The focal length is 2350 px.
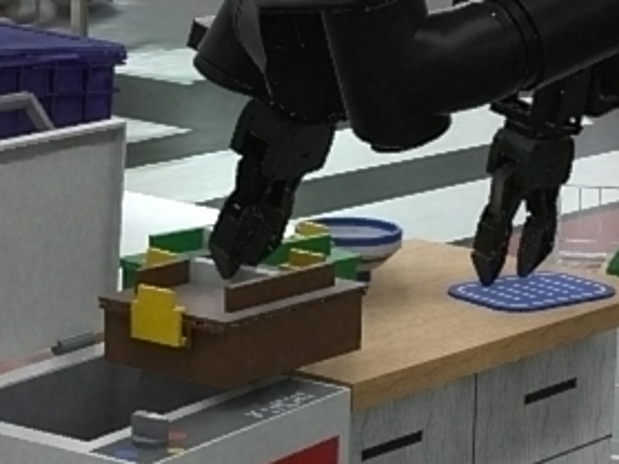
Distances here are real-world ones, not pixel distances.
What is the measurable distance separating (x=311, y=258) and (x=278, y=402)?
179mm

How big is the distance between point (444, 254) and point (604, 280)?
0.211 meters

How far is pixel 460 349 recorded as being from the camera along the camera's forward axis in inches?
91.01

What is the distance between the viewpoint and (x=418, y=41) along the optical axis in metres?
1.705

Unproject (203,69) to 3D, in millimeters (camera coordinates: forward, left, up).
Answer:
(1961, 89, 135)

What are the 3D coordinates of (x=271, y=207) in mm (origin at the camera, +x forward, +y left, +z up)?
(2135, 34, 22)

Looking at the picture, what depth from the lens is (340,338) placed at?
7.130ft

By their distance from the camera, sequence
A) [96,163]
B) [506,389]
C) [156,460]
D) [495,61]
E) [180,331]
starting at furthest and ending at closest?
[506,389] > [96,163] > [180,331] > [156,460] > [495,61]

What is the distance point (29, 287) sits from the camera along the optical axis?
86.50 inches

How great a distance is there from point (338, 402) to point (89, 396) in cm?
26.4

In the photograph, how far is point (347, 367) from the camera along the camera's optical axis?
2237 mm

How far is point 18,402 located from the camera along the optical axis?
2175 mm

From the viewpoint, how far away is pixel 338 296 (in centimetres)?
215.8

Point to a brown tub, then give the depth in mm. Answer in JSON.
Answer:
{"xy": [160, 347], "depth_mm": 2095}

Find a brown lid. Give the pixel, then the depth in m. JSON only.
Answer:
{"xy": [220, 309], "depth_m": 2.080}

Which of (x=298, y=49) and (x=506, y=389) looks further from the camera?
(x=506, y=389)

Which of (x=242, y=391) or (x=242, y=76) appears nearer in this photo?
(x=242, y=76)

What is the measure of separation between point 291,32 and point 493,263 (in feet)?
2.607

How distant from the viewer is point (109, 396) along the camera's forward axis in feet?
7.509
